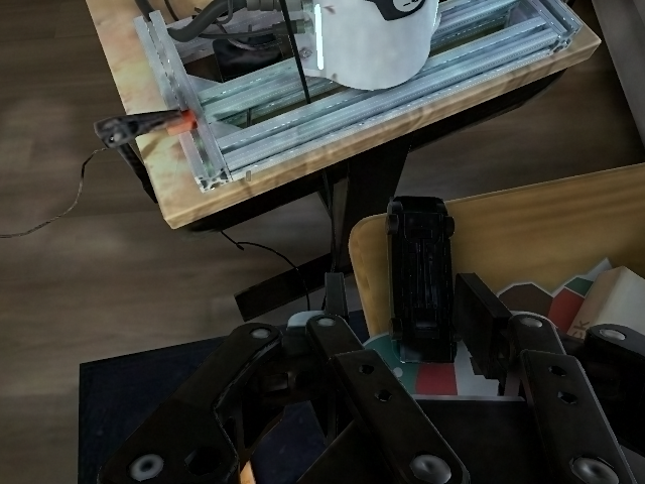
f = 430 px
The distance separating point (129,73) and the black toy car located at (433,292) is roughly 55.5 cm.
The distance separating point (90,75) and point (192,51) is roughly 112.8 cm.
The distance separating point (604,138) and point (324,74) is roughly 119.1 cm.
